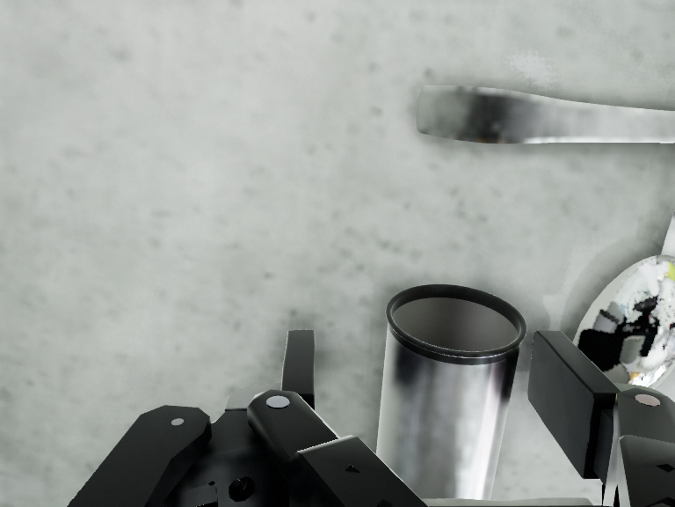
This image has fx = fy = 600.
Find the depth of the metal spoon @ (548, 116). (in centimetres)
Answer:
13.6
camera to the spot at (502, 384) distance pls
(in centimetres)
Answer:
13.7
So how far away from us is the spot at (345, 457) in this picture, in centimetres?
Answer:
9.2
